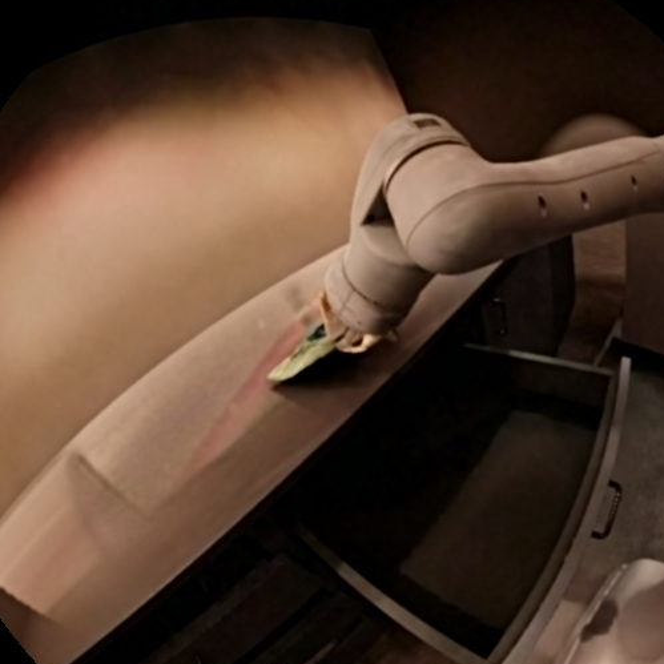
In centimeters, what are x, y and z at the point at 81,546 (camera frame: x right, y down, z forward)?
(-45.6, 34.7, 30.9)

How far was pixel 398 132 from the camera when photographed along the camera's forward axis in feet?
0.566

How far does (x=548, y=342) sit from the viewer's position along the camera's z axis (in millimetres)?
1091

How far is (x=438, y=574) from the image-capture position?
32.1 cm

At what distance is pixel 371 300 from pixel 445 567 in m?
0.395

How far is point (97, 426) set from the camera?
77.0cm

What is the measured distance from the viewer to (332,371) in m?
0.480

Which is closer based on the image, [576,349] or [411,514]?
[411,514]

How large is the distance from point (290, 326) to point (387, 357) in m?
0.347

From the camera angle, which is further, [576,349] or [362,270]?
[576,349]

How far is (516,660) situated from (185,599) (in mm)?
552

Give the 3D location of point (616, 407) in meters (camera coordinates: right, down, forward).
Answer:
(0.439, 0.105, 0.312)

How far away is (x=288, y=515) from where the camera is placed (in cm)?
43.0

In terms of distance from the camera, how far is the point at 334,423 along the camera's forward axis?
0.368 meters

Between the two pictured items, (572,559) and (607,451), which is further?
(607,451)

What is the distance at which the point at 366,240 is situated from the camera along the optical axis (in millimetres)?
227

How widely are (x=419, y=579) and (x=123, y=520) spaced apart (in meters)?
0.472

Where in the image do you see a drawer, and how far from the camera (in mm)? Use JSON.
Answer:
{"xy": [516, 466], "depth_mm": 419}
